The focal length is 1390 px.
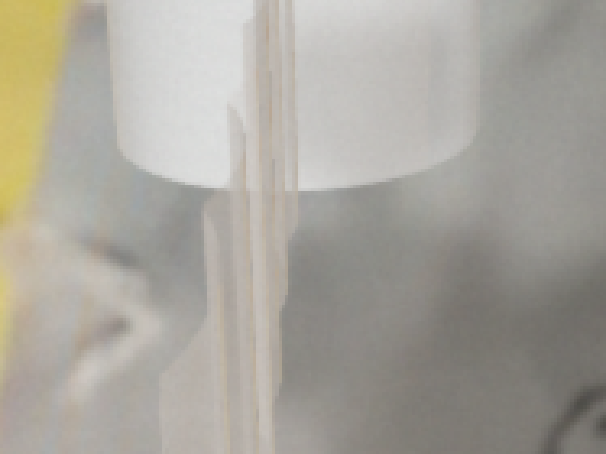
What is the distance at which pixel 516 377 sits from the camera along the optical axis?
64.0cm

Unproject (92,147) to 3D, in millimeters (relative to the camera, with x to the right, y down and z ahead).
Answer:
(-92, -35, 601)

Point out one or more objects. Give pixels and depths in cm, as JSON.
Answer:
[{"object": "tape", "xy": [367, 53], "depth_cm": 34.2}]

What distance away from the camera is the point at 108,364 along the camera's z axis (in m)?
0.641

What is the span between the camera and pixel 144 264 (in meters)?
0.622

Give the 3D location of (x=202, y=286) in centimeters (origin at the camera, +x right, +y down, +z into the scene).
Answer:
(-4.6, 2.7, 62.6)

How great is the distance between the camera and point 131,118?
14.57 inches

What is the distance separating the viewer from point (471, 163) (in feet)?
1.975

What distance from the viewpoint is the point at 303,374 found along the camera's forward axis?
2.105 feet

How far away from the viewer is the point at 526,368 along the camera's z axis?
0.638 m

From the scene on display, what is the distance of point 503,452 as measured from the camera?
65.5cm
